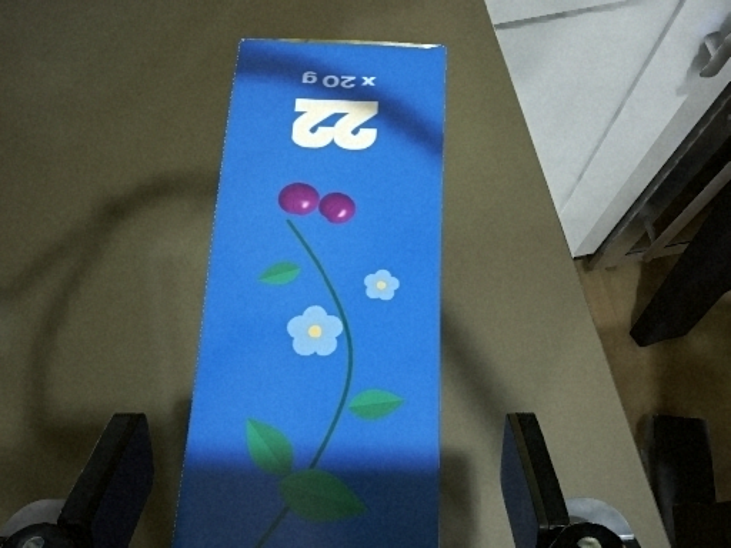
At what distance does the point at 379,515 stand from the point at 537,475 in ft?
0.11

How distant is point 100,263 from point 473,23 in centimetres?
24.4

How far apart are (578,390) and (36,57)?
34.6 centimetres

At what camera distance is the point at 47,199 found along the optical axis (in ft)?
1.18

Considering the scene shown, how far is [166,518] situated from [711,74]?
57.5 cm

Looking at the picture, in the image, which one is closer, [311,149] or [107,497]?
[107,497]

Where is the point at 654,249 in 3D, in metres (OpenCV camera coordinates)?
(0.435, -0.038, 1.028)

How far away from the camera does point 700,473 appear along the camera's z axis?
3.589 feet

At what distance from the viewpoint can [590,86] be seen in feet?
2.09

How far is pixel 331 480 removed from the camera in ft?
0.48

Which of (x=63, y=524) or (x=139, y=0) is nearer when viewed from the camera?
(x=63, y=524)

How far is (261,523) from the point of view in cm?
14.4

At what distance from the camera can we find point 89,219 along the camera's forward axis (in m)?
0.36

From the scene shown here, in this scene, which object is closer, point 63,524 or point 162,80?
point 63,524

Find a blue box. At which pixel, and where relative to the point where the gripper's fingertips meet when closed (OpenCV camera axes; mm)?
[344,341], offset (5, -21, -24)

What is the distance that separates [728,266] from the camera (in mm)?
1067

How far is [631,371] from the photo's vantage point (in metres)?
1.24

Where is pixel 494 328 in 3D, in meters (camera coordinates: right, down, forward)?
(0.062, 0.027, 0.330)
